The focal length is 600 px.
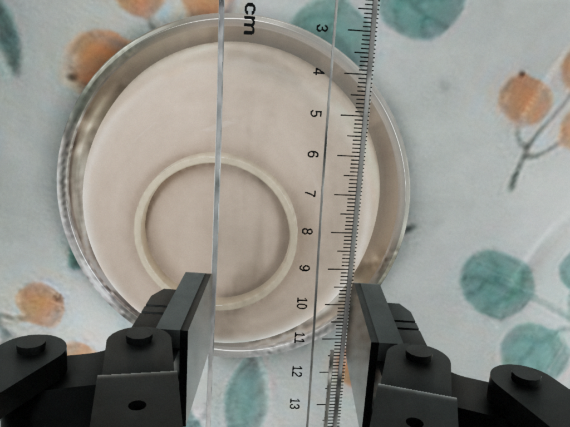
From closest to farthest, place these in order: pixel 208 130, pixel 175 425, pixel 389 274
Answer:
pixel 175 425 < pixel 208 130 < pixel 389 274

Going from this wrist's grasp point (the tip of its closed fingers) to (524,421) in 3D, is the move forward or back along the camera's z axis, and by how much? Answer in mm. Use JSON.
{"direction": "back", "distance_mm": 54}

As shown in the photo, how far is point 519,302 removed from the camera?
0.878ft

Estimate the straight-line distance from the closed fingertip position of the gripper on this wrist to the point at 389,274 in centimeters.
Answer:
12.1

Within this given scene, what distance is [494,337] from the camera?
27.2 centimetres

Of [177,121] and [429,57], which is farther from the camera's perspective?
[429,57]

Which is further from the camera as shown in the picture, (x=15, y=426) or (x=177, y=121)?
(x=177, y=121)

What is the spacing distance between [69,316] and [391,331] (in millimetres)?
193

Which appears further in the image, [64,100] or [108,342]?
[64,100]

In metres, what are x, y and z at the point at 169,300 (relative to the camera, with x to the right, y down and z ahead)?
(-0.028, 0.021, 0.145)

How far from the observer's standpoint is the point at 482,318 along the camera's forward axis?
10.64 inches

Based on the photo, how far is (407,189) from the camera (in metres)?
0.239

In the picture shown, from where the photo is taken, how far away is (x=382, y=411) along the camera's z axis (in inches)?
3.42

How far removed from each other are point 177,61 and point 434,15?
10.2cm

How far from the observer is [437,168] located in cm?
25.3

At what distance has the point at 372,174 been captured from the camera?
223 mm

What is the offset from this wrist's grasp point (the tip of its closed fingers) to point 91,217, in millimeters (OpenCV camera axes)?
(-65, -26, 53)

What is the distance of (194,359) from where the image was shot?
133 mm

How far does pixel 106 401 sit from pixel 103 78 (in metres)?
0.171

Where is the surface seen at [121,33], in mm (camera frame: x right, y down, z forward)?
(-66, -72, 242)

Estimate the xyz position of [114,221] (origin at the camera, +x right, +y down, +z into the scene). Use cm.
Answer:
(-5.7, 0.2, 20.0)

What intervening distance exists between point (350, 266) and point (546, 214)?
0.456 ft

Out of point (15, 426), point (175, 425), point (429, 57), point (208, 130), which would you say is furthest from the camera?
point (429, 57)

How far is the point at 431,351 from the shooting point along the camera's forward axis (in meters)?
0.114

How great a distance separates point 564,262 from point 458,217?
0.052 m

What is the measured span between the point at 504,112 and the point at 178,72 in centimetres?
13.3

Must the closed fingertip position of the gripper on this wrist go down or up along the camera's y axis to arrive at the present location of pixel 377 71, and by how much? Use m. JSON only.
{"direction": "up", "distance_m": 0.085}
